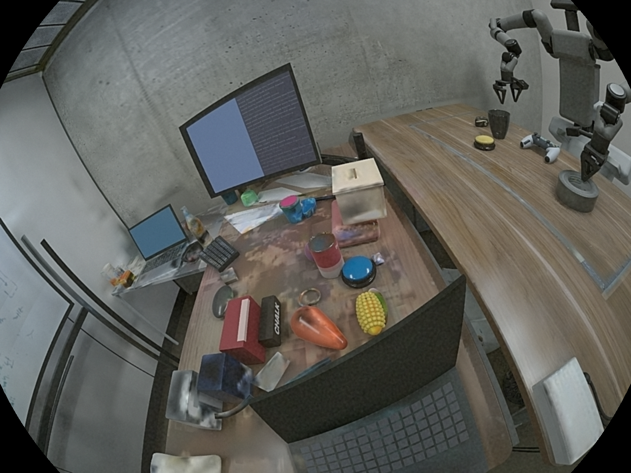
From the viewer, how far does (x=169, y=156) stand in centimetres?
122.6

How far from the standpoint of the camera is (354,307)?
0.515 m

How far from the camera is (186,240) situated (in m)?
1.222

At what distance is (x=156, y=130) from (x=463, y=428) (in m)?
1.733

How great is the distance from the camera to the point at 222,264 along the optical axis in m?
0.764

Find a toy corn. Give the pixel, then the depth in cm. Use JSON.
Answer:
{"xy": [371, 315], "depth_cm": 43.0}

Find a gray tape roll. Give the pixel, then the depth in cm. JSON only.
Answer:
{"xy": [568, 191], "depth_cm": 35.5}

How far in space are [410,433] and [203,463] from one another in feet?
1.296

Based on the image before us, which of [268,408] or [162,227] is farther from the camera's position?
[162,227]

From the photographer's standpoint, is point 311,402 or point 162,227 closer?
point 311,402

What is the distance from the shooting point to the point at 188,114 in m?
1.088

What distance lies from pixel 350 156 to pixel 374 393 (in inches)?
40.85

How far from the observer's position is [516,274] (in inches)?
13.26

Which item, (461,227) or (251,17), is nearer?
(461,227)

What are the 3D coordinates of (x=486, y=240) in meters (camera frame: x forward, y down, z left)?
(0.420, 0.009, -0.364)

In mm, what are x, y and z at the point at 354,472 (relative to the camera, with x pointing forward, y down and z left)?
(244, 373, -61)

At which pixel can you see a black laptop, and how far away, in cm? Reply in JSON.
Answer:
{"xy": [393, 395], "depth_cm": 30.7}

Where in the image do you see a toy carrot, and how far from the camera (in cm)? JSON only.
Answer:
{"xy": [313, 320], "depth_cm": 44.3}

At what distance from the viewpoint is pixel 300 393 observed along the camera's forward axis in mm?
270

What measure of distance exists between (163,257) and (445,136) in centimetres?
154.3

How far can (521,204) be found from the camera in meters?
0.445
